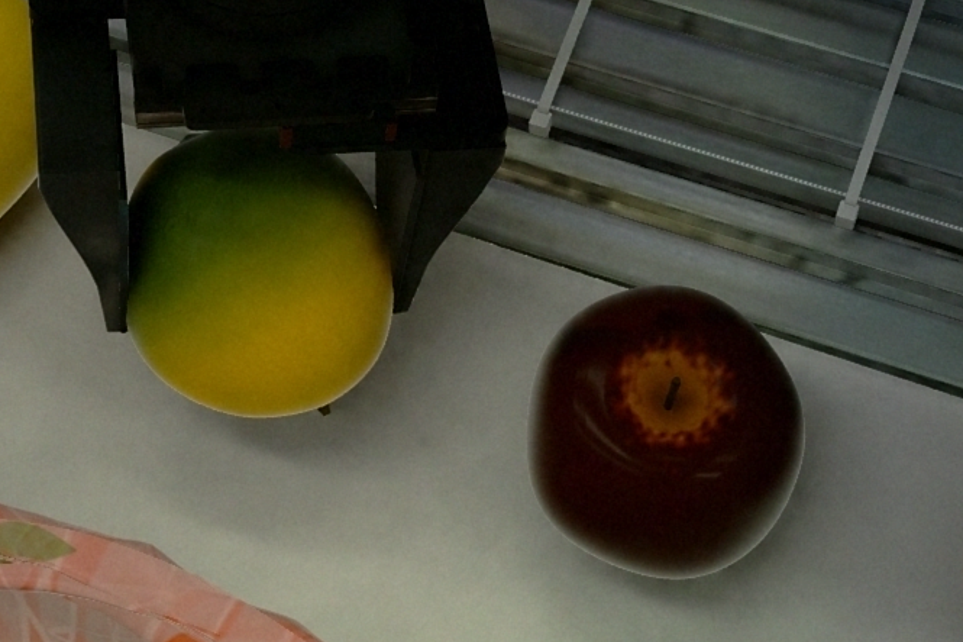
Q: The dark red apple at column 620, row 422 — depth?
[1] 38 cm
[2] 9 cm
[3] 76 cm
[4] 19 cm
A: [3]
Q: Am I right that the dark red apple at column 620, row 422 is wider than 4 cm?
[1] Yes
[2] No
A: [1]
